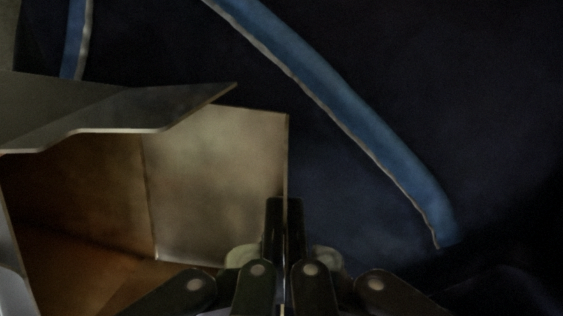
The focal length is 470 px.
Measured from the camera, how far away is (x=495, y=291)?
214 mm

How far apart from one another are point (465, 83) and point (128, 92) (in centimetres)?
14.5

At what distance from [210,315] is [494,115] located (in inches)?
5.97

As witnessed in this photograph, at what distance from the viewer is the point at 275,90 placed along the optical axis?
222mm

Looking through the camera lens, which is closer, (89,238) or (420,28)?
(420,28)

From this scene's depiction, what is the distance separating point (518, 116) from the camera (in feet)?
0.674

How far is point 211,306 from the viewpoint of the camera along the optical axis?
0.135 metres

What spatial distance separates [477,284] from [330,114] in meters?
0.103

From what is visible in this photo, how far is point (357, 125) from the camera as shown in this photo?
0.214m

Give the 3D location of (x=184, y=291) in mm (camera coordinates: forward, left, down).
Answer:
(132, 28, 38)

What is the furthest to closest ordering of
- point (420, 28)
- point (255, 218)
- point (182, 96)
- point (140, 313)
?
point (420, 28)
point (255, 218)
point (182, 96)
point (140, 313)

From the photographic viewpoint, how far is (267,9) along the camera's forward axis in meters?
0.217

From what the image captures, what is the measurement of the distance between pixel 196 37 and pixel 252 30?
0.030 m

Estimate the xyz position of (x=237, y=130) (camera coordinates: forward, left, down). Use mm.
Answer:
(176, 17, -10)

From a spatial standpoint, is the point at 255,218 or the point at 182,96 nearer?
the point at 182,96

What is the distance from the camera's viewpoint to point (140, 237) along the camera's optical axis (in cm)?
21.9

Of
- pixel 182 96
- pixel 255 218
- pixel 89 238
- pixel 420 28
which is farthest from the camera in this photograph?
pixel 89 238

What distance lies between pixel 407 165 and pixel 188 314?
128 millimetres

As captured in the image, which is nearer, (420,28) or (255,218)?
(255,218)

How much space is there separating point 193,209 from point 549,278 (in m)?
0.152

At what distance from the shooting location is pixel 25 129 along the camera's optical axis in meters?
0.148

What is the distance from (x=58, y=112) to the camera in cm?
16.0

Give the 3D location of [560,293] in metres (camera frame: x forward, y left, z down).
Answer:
(0.182, -0.110, 0.053)
